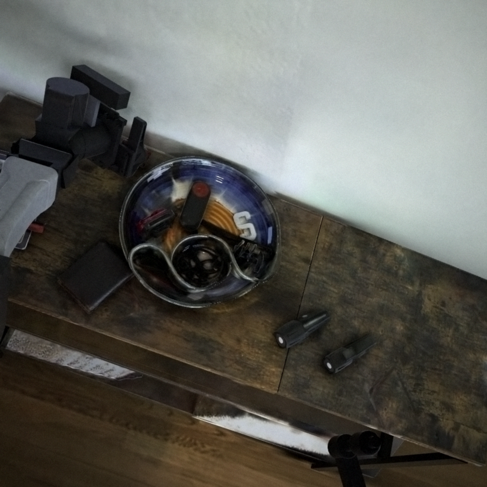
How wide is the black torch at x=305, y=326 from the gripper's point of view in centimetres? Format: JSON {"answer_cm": 3.7}
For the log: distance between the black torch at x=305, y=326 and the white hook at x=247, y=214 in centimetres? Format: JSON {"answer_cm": 22.7}
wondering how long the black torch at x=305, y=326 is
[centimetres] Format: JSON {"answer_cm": 10.3}
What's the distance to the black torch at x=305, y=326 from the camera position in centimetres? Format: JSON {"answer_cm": 93.7}
